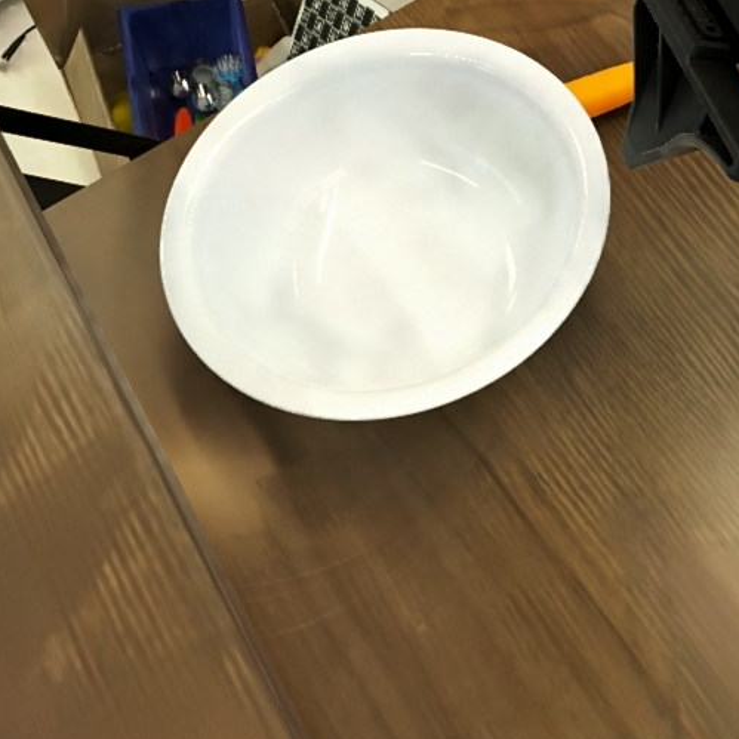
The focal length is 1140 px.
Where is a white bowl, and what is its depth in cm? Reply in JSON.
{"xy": [301, 276], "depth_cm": 58.3}
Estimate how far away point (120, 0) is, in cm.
136.9
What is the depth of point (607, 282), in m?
0.57
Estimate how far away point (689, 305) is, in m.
0.56
